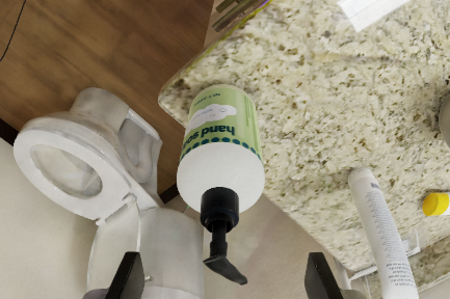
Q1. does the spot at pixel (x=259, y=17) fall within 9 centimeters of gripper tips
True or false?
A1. False

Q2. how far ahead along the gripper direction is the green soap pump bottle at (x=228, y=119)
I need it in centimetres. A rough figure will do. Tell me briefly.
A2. About 10 centimeters along the axis.

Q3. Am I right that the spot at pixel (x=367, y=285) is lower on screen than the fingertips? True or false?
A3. True.

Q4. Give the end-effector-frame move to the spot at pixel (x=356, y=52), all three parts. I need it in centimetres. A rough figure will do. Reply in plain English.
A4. Approximately 13 centimeters to the right, 12 centimeters up and 16 centimeters forward.

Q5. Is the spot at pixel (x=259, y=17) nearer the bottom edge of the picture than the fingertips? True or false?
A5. False.

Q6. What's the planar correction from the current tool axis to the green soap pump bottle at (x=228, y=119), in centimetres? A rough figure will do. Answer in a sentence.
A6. The offset is 0 centimeters to the right and 5 centimeters up.

